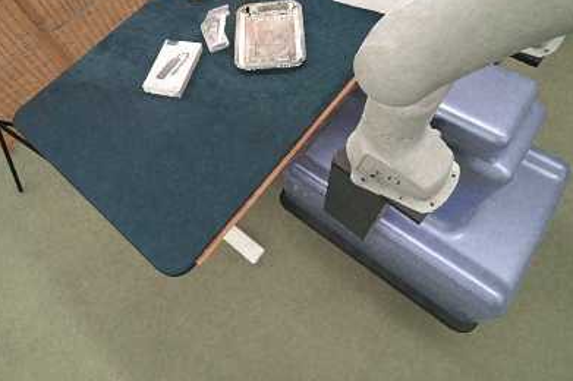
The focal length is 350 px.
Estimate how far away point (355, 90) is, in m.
1.28
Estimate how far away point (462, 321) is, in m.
1.04
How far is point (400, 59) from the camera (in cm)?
38.0
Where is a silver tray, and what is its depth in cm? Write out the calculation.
Pixel: (273, 24)
Edges: (234, 37), (304, 32)
Size in pixels = √((304 − 234)² + (37 − 32)²) = 70 px
Real size ≈ 18.9 cm
Depth = focal length × real size / size in pixels = 350 × 18.9 / 70 = 94.5 cm
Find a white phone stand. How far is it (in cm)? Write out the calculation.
Pixel: (214, 25)
Edges: (213, 52), (215, 7)
Size in pixels = √((215 − 213)² + (52 − 7)²) = 45 px
Real size ≈ 11.6 cm
Depth = focal length × real size / size in pixels = 350 × 11.6 / 45 = 90.2 cm
